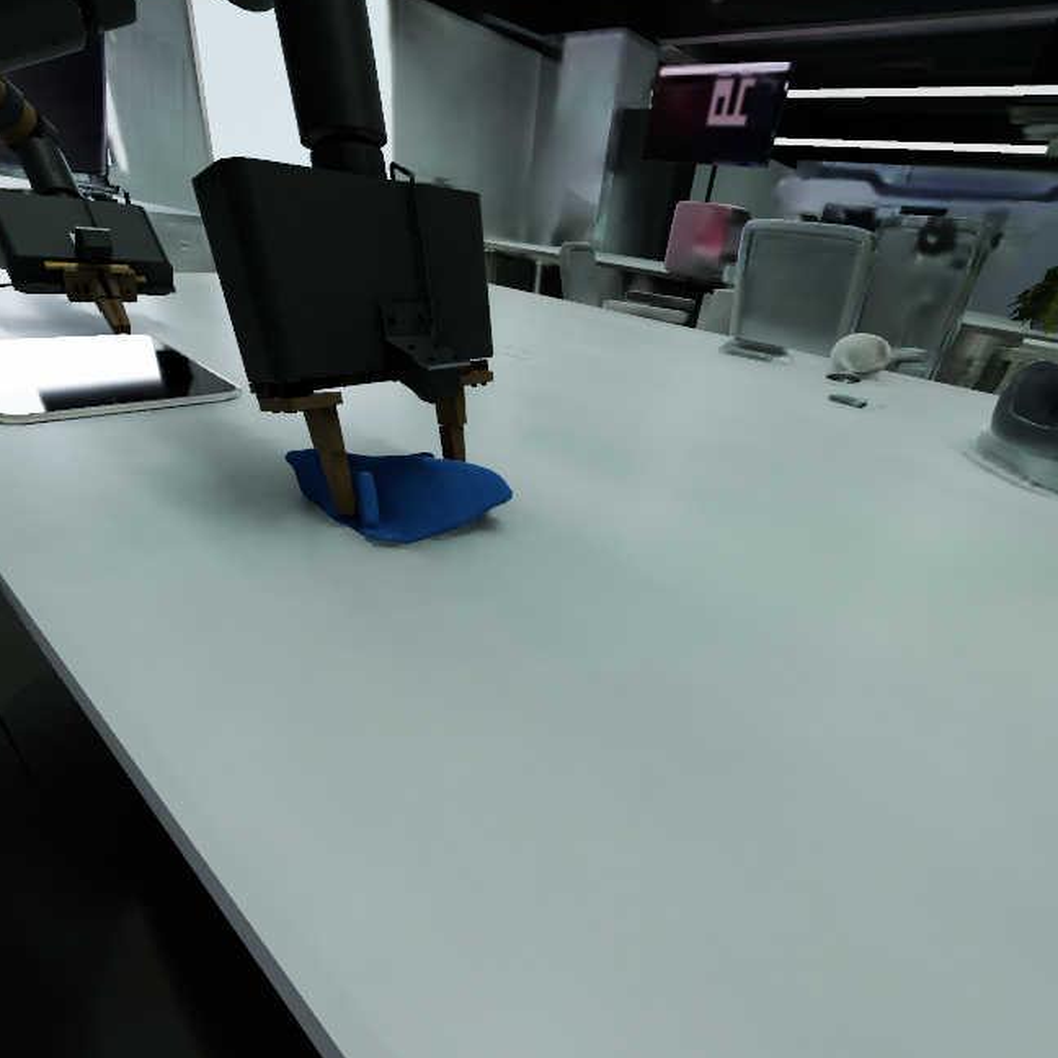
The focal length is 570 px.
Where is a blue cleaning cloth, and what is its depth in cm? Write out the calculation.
Location: (415, 490)
Edges: (303, 494), (509, 500)
Size in the image = sqrt((509 - 303)^2 + (500 - 494)^2) = 206 px
True size: about 12.2 cm
Distance = focal length * true size / size in the image = 570 * 12.2 / 206 = 33.8 cm
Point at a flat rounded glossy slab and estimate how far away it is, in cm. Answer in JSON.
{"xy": [48, 369], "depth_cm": 46.9}
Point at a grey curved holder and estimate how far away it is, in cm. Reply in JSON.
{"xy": [1044, 420], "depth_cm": 61.2}
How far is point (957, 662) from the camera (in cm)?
27.4
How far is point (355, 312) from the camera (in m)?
0.277
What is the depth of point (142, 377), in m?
0.479
